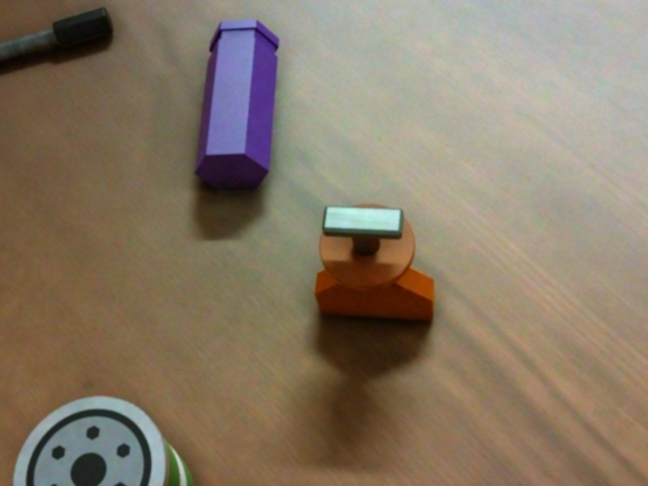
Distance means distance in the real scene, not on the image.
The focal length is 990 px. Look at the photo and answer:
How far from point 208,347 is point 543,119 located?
0.153 metres

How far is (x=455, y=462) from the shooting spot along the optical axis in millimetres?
319

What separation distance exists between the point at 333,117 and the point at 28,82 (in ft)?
0.444

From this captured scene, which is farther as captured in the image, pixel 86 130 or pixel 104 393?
pixel 86 130

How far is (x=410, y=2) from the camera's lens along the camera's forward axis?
0.415 metres

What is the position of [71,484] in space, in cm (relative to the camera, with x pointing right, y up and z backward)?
(-7.3, -7.0, -28.4)

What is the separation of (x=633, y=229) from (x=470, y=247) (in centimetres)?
5.7

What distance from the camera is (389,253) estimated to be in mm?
307

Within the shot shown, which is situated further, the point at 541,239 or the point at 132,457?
the point at 541,239

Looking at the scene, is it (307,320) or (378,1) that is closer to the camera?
(307,320)

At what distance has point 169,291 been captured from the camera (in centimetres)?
36.2

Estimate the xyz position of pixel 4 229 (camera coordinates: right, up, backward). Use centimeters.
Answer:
(-12.6, 0.5, -38.4)

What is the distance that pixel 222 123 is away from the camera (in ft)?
1.195

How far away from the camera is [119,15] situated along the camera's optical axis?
432 millimetres

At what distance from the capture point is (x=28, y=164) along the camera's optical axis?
0.398 meters

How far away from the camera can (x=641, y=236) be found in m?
0.350

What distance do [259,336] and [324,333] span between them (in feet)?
0.076
